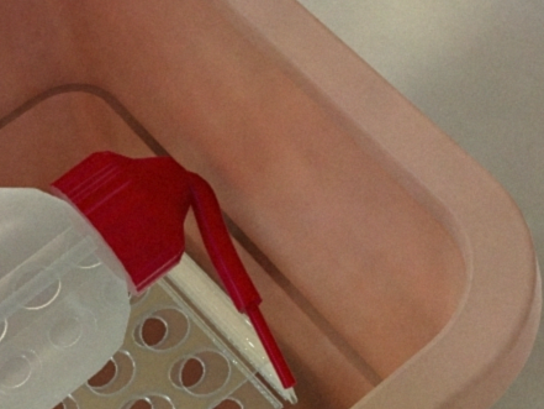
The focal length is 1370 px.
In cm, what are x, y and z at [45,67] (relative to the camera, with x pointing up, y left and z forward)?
(4.0, 6.7, 40.5)

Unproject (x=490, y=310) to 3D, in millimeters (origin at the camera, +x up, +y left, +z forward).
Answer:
(-18, -37, 233)

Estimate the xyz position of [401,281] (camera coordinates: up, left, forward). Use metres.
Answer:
(-0.016, -0.027, 0.287)

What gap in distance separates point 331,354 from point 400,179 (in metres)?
0.109

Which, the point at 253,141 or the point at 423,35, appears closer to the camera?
the point at 253,141

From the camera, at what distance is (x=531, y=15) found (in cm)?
45.3

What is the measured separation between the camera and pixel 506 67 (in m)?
0.444

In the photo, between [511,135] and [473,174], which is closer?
[473,174]

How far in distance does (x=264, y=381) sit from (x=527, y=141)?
4.46 inches

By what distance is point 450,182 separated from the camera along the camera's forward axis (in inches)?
9.77

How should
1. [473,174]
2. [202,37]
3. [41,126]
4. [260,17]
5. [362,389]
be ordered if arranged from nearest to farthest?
[473,174] → [260,17] → [202,37] → [362,389] → [41,126]

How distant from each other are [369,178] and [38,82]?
0.551 feet

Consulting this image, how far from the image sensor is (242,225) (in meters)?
0.370

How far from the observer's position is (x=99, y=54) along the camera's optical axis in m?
0.392

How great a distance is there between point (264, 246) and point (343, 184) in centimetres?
8.3

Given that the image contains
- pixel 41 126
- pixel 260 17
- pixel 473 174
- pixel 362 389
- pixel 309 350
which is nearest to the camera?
pixel 473 174

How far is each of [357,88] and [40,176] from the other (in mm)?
187

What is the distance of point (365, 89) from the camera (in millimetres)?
263

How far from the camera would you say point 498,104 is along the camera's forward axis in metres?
0.436

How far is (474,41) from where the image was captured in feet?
1.482

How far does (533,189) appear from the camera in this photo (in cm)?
41.7

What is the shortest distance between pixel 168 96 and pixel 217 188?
2.9 centimetres

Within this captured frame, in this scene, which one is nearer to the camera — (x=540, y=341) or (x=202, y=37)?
(x=202, y=37)
